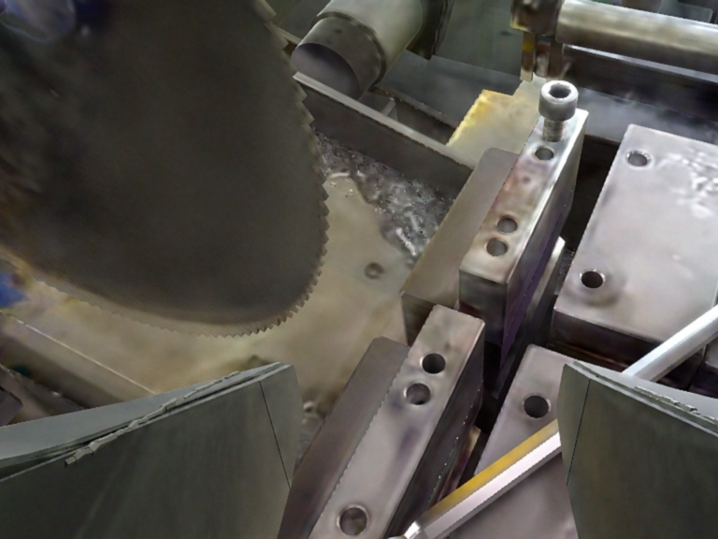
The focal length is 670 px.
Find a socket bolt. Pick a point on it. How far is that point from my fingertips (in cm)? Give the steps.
Where the fingertips would meet: at (426, 353), depth ≈ 10.4 cm
Socket bolt: at (564, 103), depth ≈ 27.4 cm
Ahead = object depth − fingertip depth = 27.4 − 10.4 = 17.0 cm
Right of the fingertips ≈ 5.0 cm
Down from the fingertips ≈ -8.1 cm
Straight-line distance = √(ahead² + right² + down²) = √(17.0² + 5.0² + (-8.1)²) = 19.5 cm
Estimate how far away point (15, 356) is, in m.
0.557
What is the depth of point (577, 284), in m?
0.247
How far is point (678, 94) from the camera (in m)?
0.589
